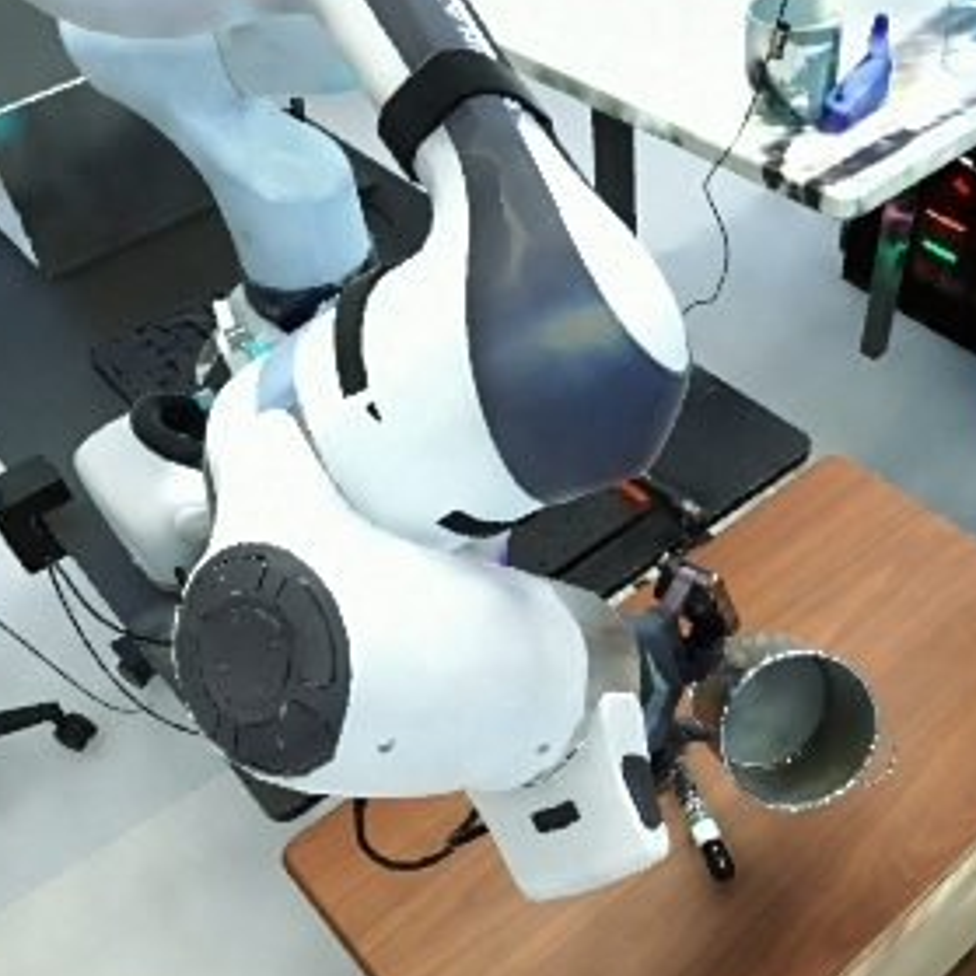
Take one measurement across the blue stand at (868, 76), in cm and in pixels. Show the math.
True span: about 11.4 cm
Edges: (837, 129), (888, 44)
Span in pixels = sqrt((888 - 837)^2 + (129 - 44)^2) = 99 px
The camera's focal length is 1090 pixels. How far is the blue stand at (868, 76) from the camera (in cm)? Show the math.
Distance from the camera = focal length * true span / span in pixels = 1090 * 11.4 / 99 = 125.5 cm
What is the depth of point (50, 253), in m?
1.29
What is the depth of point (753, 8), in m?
1.25
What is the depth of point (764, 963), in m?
0.71
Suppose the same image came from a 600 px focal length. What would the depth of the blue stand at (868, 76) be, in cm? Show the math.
Distance from the camera = focal length * true span / span in pixels = 600 * 11.4 / 99 = 69.1 cm
